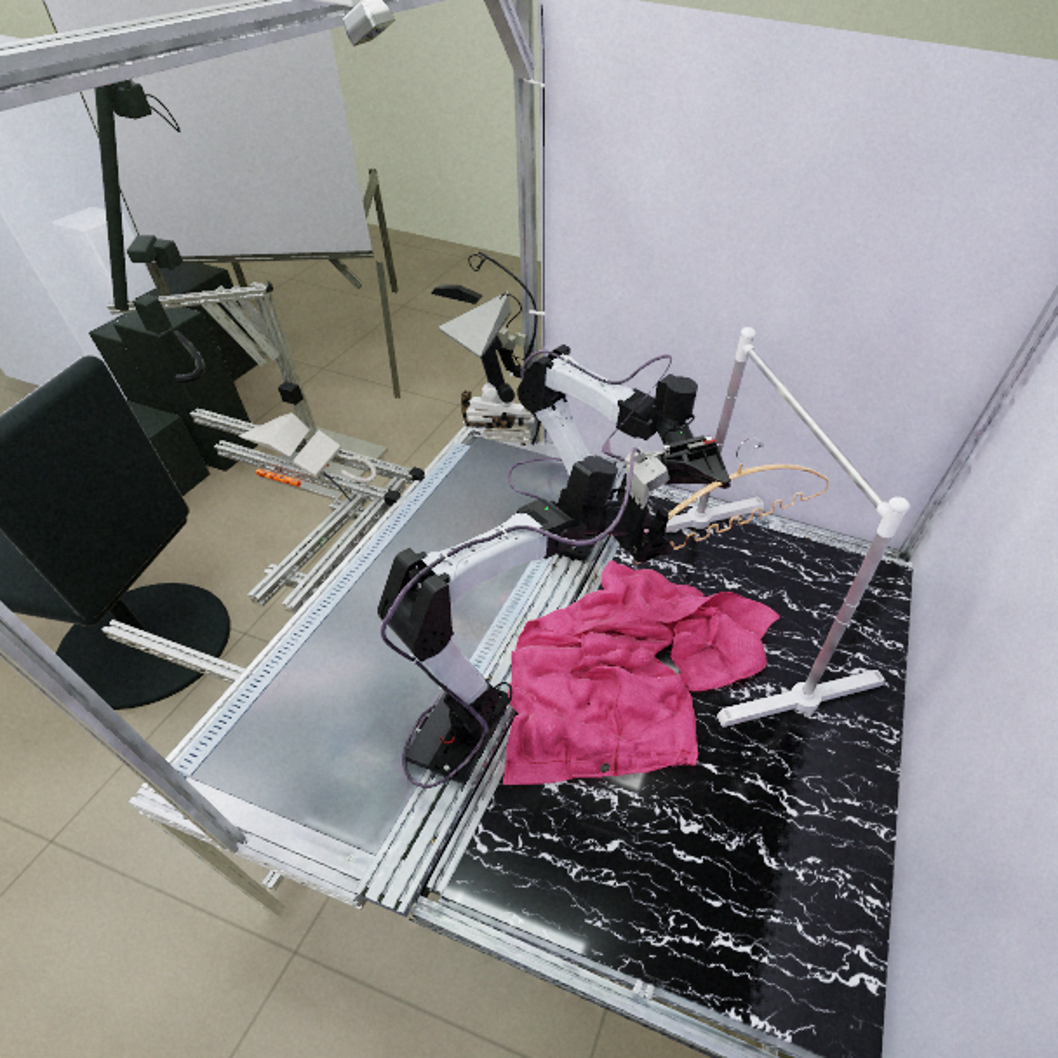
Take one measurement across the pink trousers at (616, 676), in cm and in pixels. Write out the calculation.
Physical size ~ 44.6 cm
Endpoints: (511, 669), (727, 684)
Size in the image = sqrt((727 - 511)**2 + (684 - 669)**2) = 217 px
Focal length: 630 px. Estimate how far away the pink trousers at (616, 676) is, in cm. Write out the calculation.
Distance from the camera = focal length * physical size / size in the image = 630 * 44.6 / 217 = 129.5 cm
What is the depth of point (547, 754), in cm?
117.6
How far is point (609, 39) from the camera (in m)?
1.112
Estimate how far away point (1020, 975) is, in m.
0.688
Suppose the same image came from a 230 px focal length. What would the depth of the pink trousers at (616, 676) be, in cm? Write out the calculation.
Distance from the camera = focal length * physical size / size in the image = 230 * 44.6 / 217 = 47.3 cm
